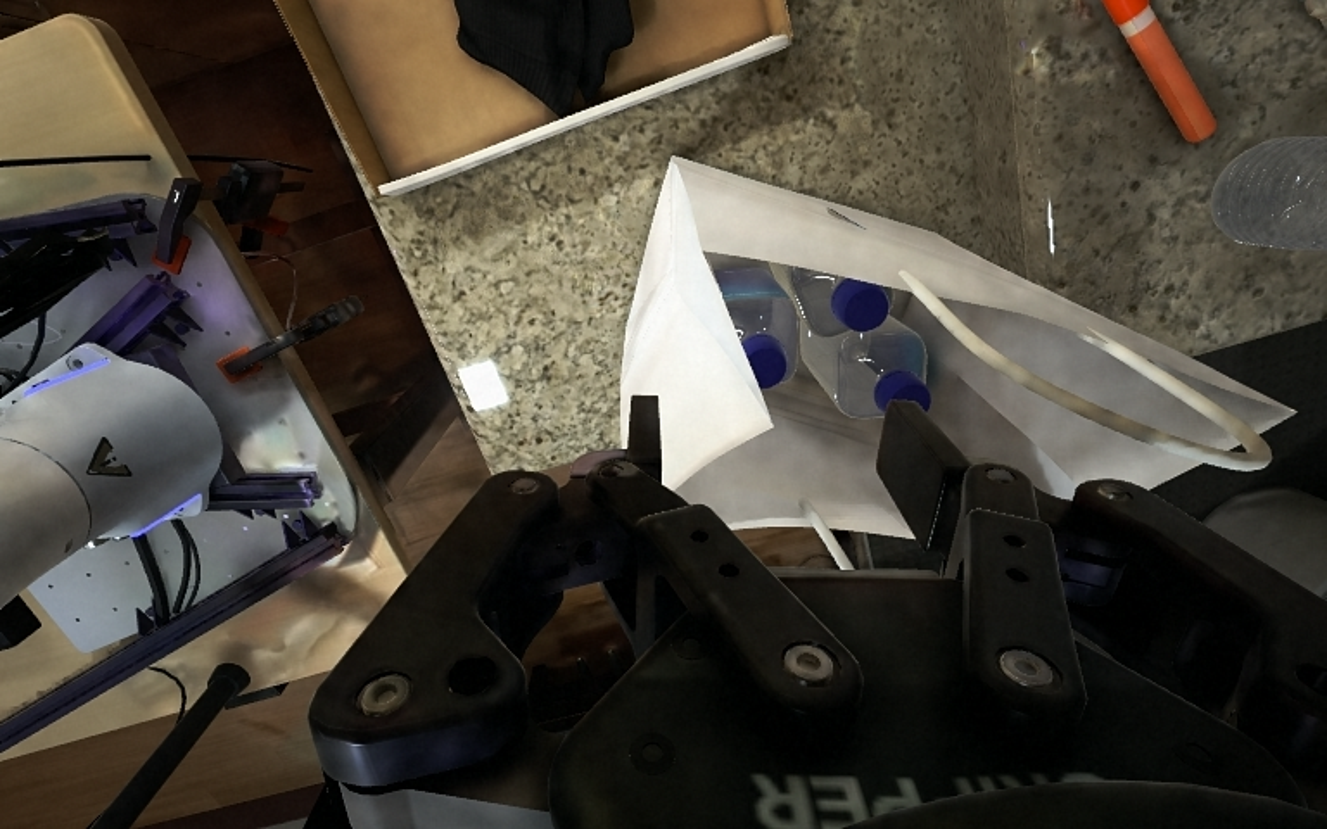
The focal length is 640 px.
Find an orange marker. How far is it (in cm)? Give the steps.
Pixel: (1175, 75)
Opposite edges: (1134, 17), (1205, 138)
Size in pixels = sqrt((1205 - 1134)^2 + (138 - 17)^2) = 140 px
Physical size: about 8.7 cm
Distance from the camera = focal length * physical size / size in pixels = 640 * 8.7 / 140 = 39.8 cm
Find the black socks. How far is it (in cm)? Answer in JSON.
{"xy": [610, 16], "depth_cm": 44.2}
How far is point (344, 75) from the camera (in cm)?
48.0
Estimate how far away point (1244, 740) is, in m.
0.074
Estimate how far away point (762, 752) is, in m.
0.071
